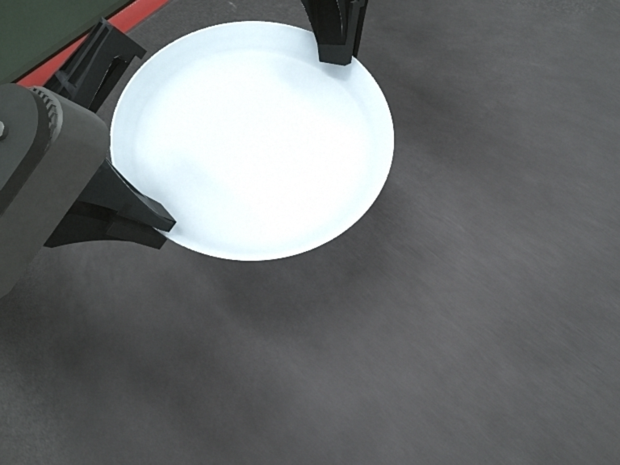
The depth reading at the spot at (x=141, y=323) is 16.4 inches.
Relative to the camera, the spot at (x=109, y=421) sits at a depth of 15.2 inches.
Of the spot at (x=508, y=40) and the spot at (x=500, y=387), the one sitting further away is the spot at (x=508, y=40).
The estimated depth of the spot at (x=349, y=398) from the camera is 15.7 inches.
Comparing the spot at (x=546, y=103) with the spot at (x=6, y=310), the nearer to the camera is the spot at (x=6, y=310).
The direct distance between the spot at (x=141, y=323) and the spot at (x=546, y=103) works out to 18.1 inches.
